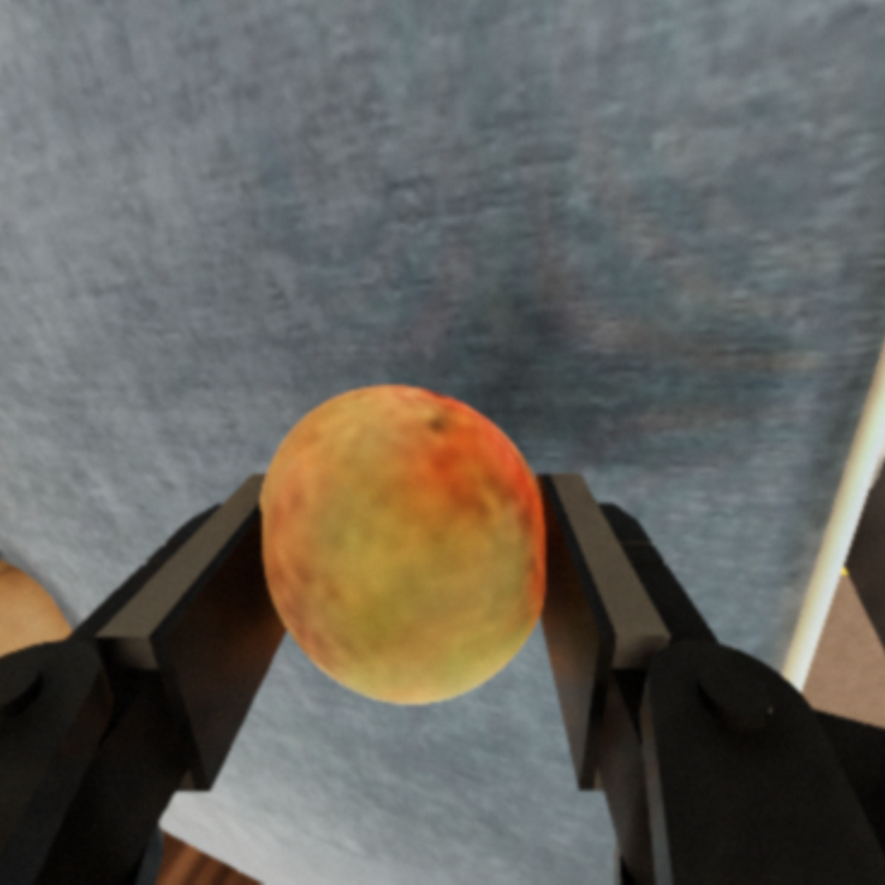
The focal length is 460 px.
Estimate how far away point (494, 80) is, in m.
0.088
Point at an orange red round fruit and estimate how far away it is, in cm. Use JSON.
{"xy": [405, 551], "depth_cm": 5.5}
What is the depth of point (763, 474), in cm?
10.6
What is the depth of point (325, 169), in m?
0.108
